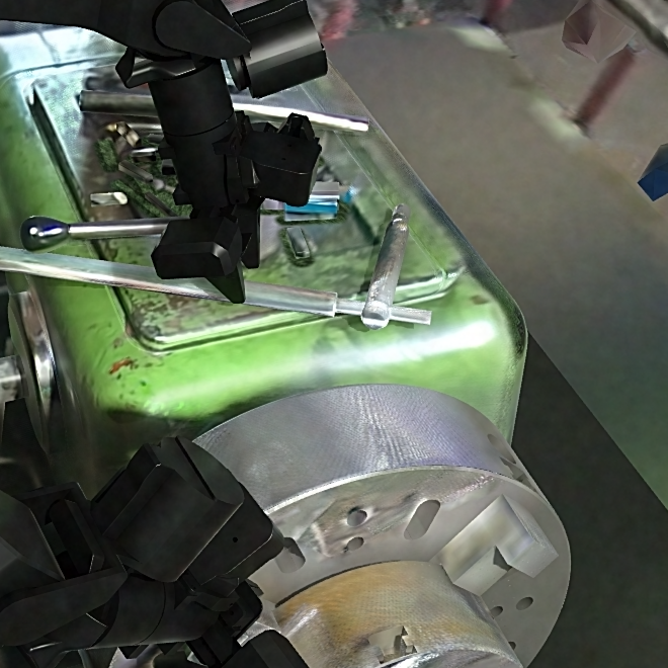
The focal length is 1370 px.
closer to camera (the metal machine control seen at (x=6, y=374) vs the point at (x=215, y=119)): The point at (x=215, y=119).
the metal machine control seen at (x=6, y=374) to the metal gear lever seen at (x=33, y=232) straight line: 21.1 cm.
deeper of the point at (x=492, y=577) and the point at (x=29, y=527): The point at (x=492, y=577).
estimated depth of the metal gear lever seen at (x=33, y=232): 114.4 cm.
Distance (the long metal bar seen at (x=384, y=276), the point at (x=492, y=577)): 27.4 cm.
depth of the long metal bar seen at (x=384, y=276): 115.4 cm.
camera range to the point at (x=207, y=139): 103.4 cm.
